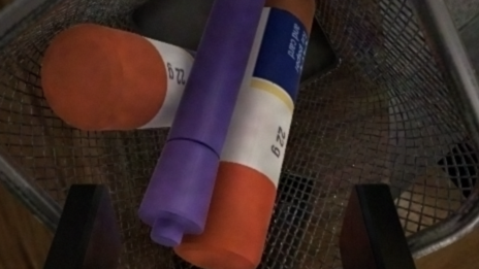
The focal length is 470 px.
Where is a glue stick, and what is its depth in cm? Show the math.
Pixel: (112, 74)
Opposite edges: (97, 130), (126, 32)
Apparent size = √((126 - 97)² + (130 - 32)²) = 102 px
Physical size ≈ 2.6 cm
Depth = focal length × physical size / apparent size = 470 × 2.6 / 102 = 12.0 cm
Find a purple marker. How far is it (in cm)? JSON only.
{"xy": [172, 185], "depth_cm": 11.9}
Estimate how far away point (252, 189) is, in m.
0.13
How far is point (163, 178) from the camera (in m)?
0.12
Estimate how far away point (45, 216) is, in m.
0.11
